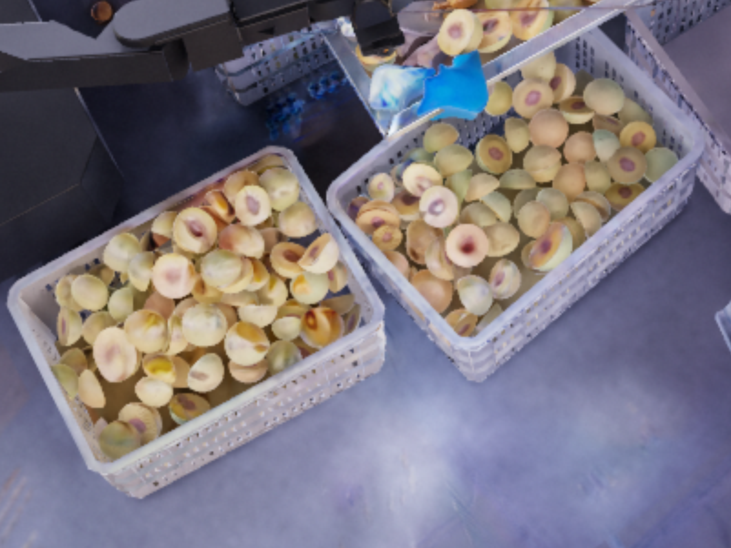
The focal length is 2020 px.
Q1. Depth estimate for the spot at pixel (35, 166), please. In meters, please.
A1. Approx. 3.29 metres

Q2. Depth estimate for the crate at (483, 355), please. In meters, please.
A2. Approx. 3.20 metres

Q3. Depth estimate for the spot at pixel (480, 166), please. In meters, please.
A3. Approx. 3.23 metres

